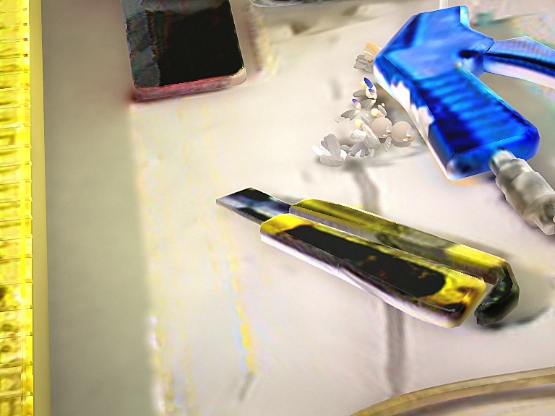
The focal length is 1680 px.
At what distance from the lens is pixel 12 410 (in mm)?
805

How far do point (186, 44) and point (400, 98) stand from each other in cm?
15.3

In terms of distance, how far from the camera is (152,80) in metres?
1.073

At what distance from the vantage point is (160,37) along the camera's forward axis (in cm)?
110.7

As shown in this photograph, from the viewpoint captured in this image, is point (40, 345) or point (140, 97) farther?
point (140, 97)

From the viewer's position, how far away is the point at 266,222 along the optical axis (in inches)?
37.81

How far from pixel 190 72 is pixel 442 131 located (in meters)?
0.179

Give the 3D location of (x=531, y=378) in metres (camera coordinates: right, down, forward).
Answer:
(0.131, 0.088, 0.867)

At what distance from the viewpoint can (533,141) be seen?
0.993 meters

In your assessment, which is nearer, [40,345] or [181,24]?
[40,345]

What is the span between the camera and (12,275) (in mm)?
877

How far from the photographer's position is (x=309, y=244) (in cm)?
94.4

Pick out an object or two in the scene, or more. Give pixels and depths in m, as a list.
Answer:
- yellow black utility knife [452,299]: 0.906 m
- blue air blow gun [478,136]: 0.993 m
- tan air hose [425,398]: 0.863 m

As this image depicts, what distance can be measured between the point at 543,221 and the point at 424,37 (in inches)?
6.96

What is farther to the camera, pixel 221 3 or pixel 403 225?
pixel 221 3

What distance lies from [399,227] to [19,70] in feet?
0.827

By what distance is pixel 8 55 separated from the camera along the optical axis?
102.2cm

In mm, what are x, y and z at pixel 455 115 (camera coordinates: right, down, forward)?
(107, -55, 1007)
